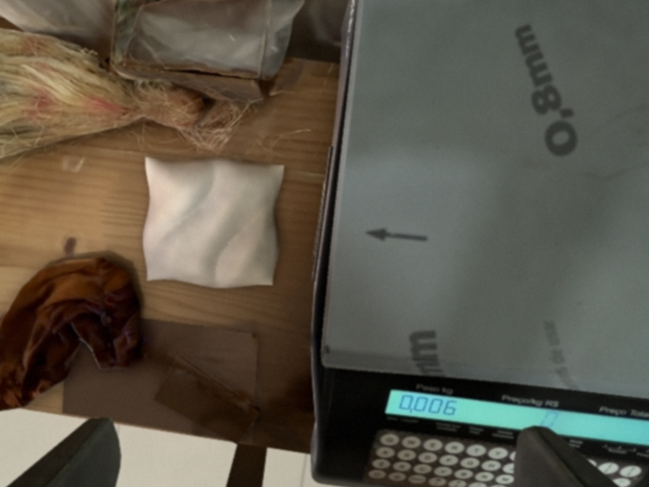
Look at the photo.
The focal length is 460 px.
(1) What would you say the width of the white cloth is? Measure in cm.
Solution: 13.9 cm.
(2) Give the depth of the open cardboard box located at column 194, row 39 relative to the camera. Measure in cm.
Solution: 42.3 cm.
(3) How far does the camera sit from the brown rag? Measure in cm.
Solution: 47.8 cm.
